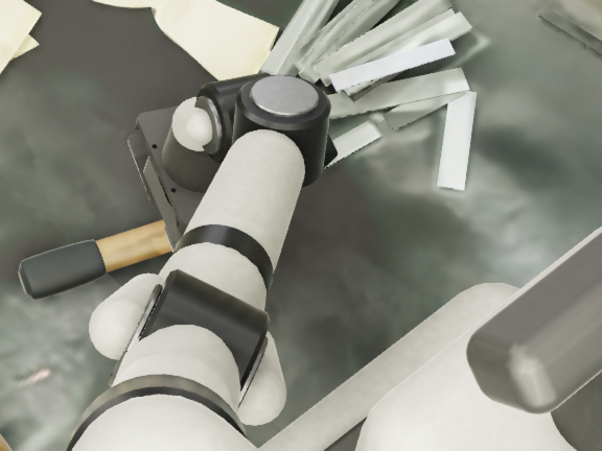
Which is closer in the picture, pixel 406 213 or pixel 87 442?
pixel 87 442

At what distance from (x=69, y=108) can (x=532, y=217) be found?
389mm

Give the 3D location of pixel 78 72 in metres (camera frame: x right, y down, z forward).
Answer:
(-0.184, -0.127, 1.725)

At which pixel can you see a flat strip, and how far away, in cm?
(414, 58), 173.0 cm

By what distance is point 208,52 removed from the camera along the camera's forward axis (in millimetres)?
1743

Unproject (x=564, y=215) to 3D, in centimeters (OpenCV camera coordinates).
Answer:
(21.5, -0.8, 170.2)

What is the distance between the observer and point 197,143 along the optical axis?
145.8 cm

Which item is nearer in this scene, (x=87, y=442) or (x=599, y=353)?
(x=599, y=353)

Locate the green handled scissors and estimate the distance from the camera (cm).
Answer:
[561, 22], 178.5 cm

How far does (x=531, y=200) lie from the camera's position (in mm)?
1705

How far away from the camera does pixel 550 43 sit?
178.2cm

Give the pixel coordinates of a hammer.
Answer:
(95, 256)

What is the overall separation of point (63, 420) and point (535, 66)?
0.511 metres

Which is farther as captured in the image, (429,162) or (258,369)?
(429,162)

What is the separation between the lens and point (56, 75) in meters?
1.721

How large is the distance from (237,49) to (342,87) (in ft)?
0.331

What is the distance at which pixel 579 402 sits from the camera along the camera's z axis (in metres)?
0.900

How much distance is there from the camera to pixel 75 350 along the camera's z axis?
160.4cm

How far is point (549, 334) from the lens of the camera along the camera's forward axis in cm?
79.6

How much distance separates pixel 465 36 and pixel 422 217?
0.184 meters

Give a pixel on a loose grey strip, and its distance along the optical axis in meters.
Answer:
(366, 135), 1.718 meters
